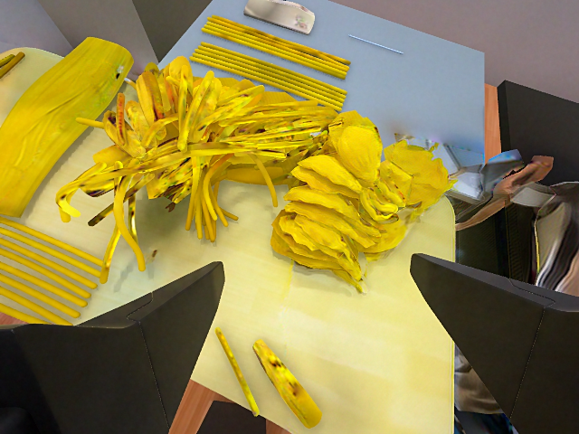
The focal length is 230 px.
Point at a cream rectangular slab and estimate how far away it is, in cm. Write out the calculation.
Position in the image: (287, 10)
Endpoints: (248, 2), (313, 23)
Span in the image = √((313 - 248)² + (23 - 2)²) = 68 px
Actual span ≈ 15.2 cm
Distance from the camera = focal length · actual span / span in the image = 230 · 15.2 / 68 = 51.4 cm
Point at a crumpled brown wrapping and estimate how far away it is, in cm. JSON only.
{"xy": [555, 216], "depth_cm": 29.8}
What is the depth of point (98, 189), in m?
0.21
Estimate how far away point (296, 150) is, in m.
0.29
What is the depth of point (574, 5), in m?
0.89
